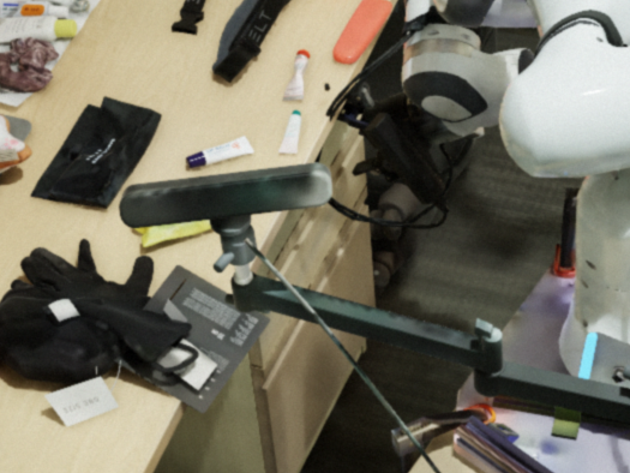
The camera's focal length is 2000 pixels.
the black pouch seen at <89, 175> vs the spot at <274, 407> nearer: the black pouch seen at <89, 175>
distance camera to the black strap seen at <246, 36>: 259 cm
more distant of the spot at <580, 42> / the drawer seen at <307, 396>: the drawer seen at <307, 396>
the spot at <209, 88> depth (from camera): 257 cm
